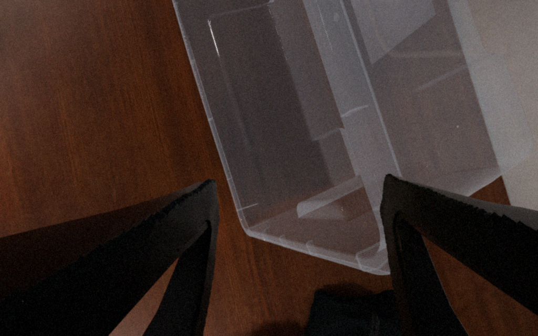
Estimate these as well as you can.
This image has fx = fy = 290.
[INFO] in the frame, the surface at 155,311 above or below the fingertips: below
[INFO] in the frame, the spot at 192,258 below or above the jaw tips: below
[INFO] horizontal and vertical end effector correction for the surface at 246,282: left: 37 mm; down: 243 mm
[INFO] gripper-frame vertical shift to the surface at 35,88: down: 19 mm
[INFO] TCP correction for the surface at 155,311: left: 143 mm; down: 255 mm
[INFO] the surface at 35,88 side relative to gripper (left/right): left
